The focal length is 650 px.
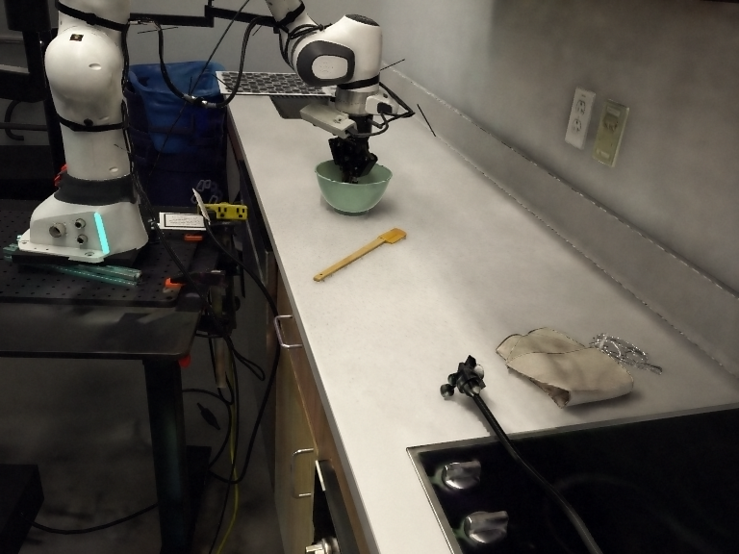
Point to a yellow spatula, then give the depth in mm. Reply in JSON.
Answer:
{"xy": [383, 239], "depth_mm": 1284}

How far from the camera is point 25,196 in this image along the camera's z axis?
256.9 centimetres

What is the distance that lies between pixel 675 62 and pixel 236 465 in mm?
1540

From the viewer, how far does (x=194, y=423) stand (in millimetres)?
2076

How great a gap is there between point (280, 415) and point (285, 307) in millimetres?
302

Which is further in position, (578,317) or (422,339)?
(578,317)

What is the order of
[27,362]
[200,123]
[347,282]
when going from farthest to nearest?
[200,123], [27,362], [347,282]

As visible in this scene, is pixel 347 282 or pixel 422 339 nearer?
pixel 422 339

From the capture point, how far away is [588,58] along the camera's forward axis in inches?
51.58

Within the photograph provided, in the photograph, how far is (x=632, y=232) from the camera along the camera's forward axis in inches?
46.62

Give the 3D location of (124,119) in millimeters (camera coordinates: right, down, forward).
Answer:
(-422, -271, 1123)

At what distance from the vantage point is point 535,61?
1504mm

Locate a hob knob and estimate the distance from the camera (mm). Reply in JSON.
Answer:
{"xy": [481, 523], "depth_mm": 648}

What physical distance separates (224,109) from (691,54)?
6.515ft

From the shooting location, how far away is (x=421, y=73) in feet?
7.23

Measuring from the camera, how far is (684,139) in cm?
107.2

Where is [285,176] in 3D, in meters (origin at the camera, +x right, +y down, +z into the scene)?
(-0.206, -0.245, 1.590)

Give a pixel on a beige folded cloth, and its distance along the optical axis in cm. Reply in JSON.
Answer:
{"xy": [558, 360], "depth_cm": 93.2}

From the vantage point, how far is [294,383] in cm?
123.6

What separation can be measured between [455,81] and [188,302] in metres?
1.16
